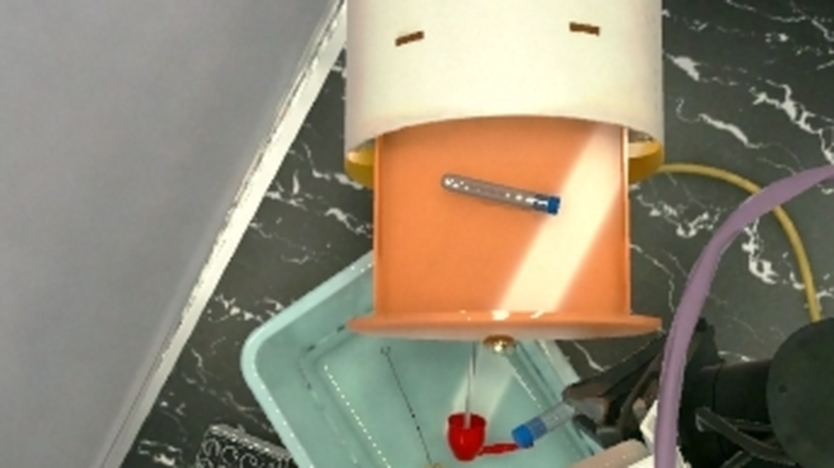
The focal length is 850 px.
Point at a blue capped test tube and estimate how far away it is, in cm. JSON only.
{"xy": [515, 197], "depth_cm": 59.1}
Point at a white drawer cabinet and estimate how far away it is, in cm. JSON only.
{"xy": [486, 78], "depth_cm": 54.6}
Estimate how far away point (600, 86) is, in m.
0.555
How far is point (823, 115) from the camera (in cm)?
75.9
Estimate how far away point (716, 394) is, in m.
0.395
